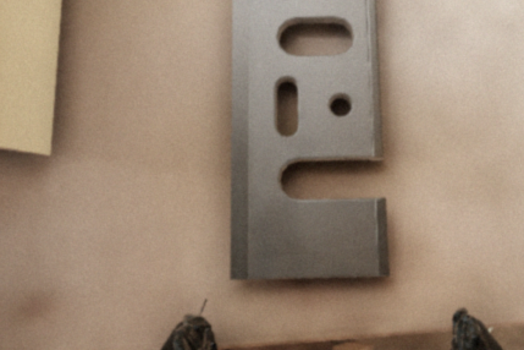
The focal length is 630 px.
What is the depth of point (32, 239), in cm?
12.1
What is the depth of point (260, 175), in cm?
12.0
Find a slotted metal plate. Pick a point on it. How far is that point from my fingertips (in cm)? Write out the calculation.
Where the fingertips would meet: pixel (328, 334), depth ≈ 11.2 cm
Slotted metal plate: pixel (337, 240), depth ≈ 11.7 cm
Forward = object depth - fingertip depth = 11.7 - 11.2 = 0.5 cm
Right of the fingertips ≈ 0.2 cm
Down from the fingertips ≈ -1.6 cm
Total distance = sqrt(forward^2 + right^2 + down^2) = sqrt(0.5^2 + 0.2^2 + (-1.6)^2) = 1.7 cm
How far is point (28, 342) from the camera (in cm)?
11.7
